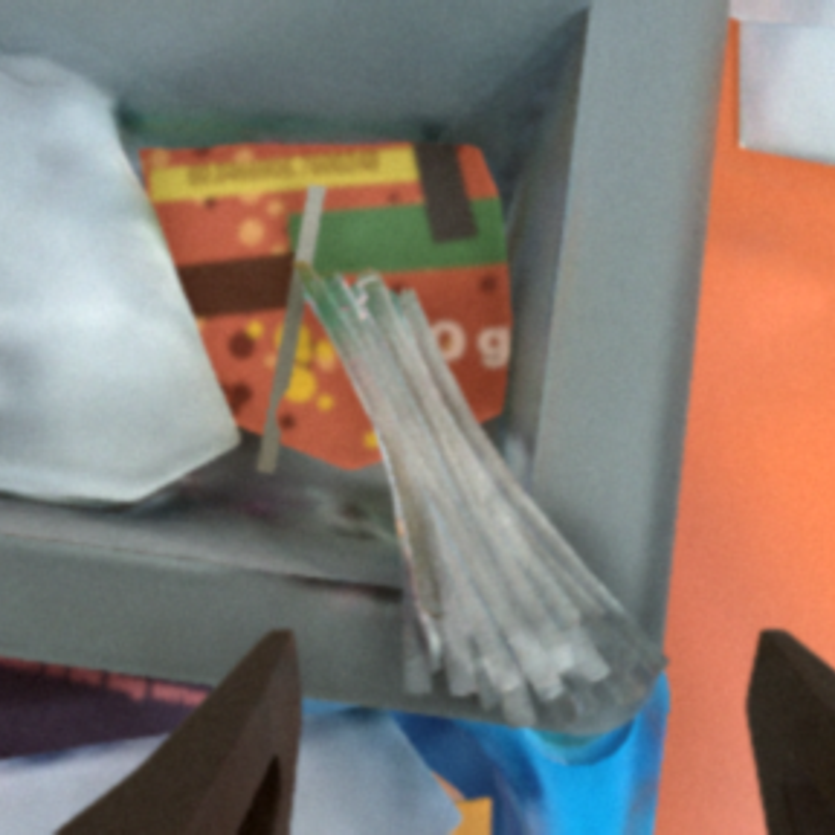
- In the picture from the camera on the wrist, what's the up/down difference between the thin grey strip near (297, 314) and the gripper's direction line?
- Up: 0.003 m.
- Is 0.09 m more than the distance from the fingertips to the surface at (73, 53)?
A. Yes
B. No
- B. No
- Tell me whether the thin grey strip near (297, 314) sits left of the fingers.
A. No
B. Yes
- B. Yes
- Does the surface at (166, 314) lie on the left-hand or right-hand side of the gripper?
A. left
B. right
- A. left
- Relative to the gripper, how far over to the left or right is the surface at (552, 627)?
- Right: 0.004 m.
- How far forward is the thin grey strip near (297, 314), measured from the fingertips along where the gripper points?
A. 0.242 m
B. 0.154 m
C. 0.098 m
- C. 0.098 m
